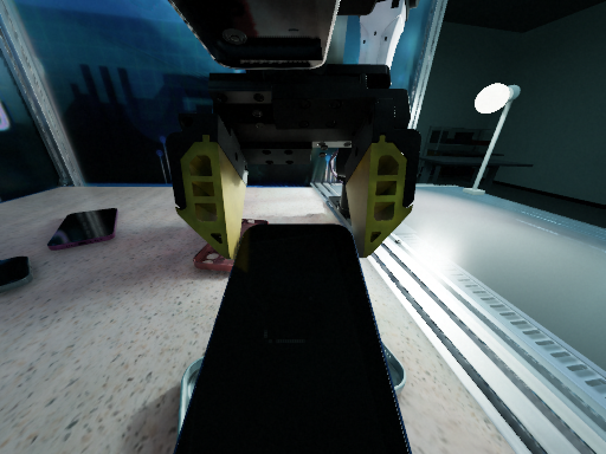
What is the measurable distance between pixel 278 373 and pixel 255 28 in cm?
11.8

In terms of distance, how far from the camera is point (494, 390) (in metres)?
0.151

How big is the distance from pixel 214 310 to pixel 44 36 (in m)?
0.818

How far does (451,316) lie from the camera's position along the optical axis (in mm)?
221

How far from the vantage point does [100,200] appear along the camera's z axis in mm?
480

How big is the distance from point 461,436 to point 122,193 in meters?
0.734

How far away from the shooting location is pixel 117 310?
0.658 feet

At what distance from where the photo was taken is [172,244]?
317 millimetres

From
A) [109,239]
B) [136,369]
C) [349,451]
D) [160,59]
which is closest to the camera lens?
[349,451]

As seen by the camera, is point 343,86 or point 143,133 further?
point 143,133

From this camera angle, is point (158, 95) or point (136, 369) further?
point (158, 95)

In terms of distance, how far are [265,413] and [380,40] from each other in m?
0.451

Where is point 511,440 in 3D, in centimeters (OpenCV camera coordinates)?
(12.8, 13.1, 12.6)

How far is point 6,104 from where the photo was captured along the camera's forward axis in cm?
48.2

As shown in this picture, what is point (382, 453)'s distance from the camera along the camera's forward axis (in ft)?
0.200

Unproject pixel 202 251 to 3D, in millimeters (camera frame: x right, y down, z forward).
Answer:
(-141, 34, 290)

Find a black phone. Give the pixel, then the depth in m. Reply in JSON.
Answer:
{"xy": [95, 221], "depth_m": 0.357}

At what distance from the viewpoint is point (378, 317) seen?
20.7cm
